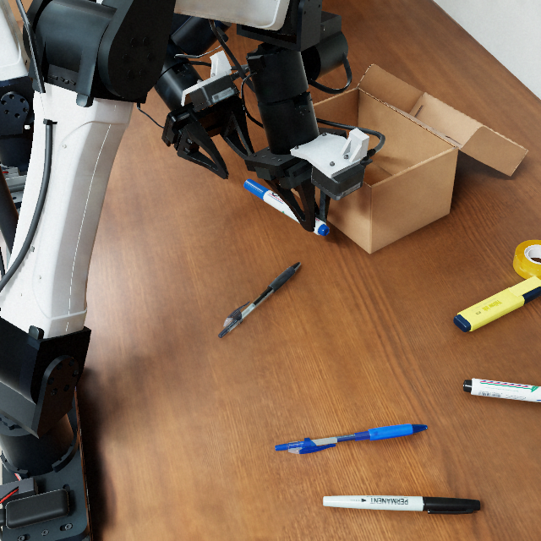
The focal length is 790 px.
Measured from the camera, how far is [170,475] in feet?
2.413

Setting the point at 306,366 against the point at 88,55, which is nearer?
the point at 88,55

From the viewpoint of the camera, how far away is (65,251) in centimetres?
62.4

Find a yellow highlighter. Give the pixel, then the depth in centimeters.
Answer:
[483,310], 85.8 centimeters

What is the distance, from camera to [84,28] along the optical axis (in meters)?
0.571

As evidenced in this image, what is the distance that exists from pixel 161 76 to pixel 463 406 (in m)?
0.540

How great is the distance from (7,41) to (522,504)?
767 mm

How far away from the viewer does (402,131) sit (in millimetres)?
1018

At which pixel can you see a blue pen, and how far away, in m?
(314, 444), 0.742 m

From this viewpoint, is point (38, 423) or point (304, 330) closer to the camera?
point (38, 423)

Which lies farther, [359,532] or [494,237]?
[494,237]

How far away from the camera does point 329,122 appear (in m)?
0.923

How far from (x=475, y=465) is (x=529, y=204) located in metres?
0.415

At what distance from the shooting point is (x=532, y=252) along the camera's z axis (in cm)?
92.7

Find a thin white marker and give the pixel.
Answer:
(377, 501)

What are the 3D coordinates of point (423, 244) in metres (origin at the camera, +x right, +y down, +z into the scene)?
(0.187, -0.032, 0.966)

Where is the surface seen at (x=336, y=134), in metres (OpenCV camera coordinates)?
(0.072, -0.148, 0.864)

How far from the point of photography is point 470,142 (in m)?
0.942

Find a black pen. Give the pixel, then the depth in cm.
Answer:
(233, 321), 86.7 cm

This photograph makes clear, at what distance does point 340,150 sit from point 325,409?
0.264 metres

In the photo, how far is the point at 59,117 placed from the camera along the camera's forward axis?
0.593 m
